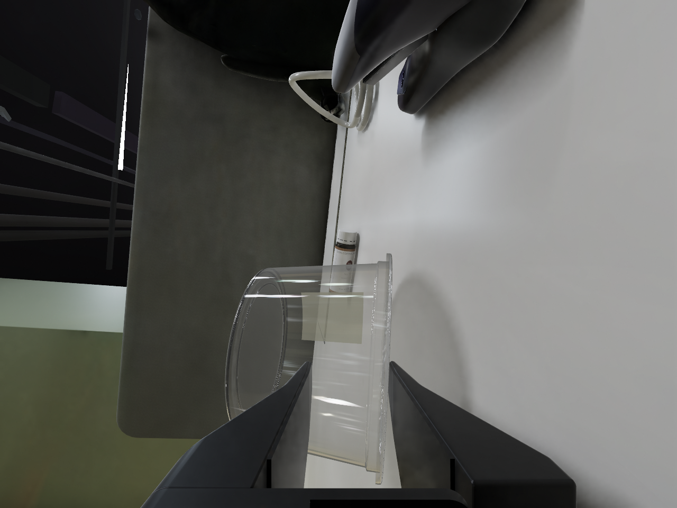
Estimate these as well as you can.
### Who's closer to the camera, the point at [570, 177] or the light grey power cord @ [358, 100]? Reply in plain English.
Pretty sure it's the point at [570, 177].

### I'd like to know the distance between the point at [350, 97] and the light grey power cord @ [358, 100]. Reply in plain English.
They're about 22.3cm apart.

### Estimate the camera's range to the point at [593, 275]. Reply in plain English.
The point at [593, 275] sits about 8.4cm away.

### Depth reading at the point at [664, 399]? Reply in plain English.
I'd estimate 6.6cm.

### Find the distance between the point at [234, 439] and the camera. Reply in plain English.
The point at [234, 439] sits about 8.0cm away.

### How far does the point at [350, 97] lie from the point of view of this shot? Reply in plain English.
About 57.5cm from the camera.

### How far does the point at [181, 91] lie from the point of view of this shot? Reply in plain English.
About 68.9cm from the camera.

